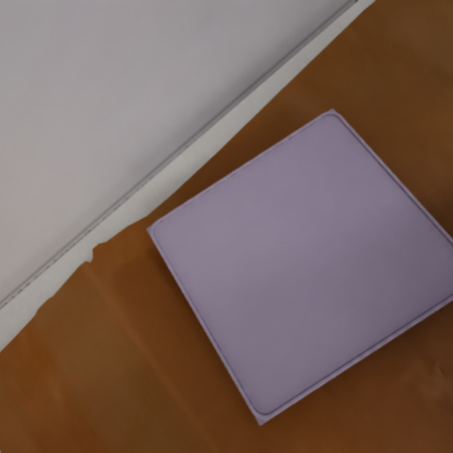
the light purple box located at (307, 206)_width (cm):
15.3
